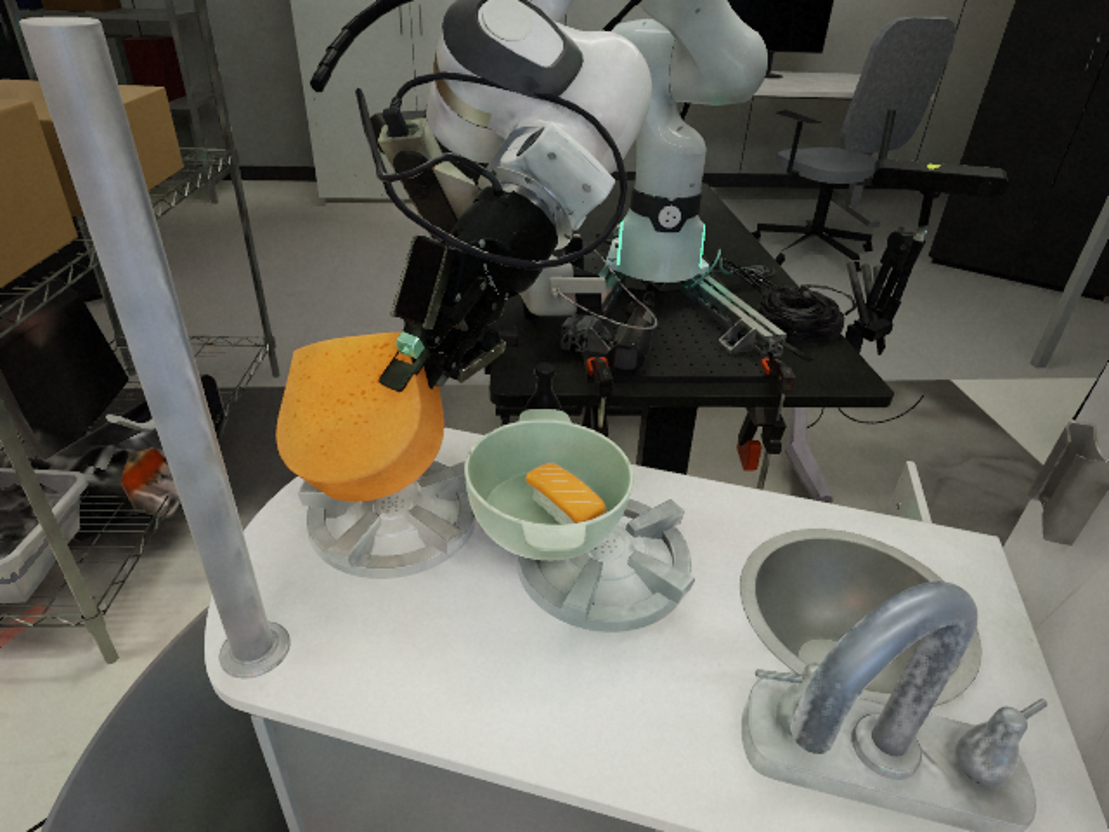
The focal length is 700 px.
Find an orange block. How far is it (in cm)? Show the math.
Position in the image: (345, 420)
Edge pixels: (277, 427), (443, 409)
Apparent size = √((443 − 277)² + (427 − 409)²) = 167 px
Physical size ≈ 11.8 cm
Distance from the camera = focal length × physical size / apparent size = 700 × 11.8 / 167 = 49.5 cm
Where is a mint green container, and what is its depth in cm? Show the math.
Position in the image: (496, 472)
Edge pixels: (475, 445), (614, 528)
Apparent size = √((614 − 475)² + (528 − 445)²) = 162 px
Physical size ≈ 12.0 cm
Distance from the camera = focal length × physical size / apparent size = 700 × 12.0 / 162 = 51.9 cm
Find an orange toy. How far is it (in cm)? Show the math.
Position in the image: (560, 493)
Edge pixels: (548, 512), (578, 478)
Apparent size = √((578 − 548)² + (512 − 478)²) = 45 px
Physical size ≈ 3.3 cm
Distance from the camera = focal length × physical size / apparent size = 700 × 3.3 / 45 = 51.3 cm
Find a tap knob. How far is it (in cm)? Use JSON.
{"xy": [1000, 756], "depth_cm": 37.1}
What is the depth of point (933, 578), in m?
0.534
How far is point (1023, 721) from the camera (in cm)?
36.4
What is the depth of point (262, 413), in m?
2.266
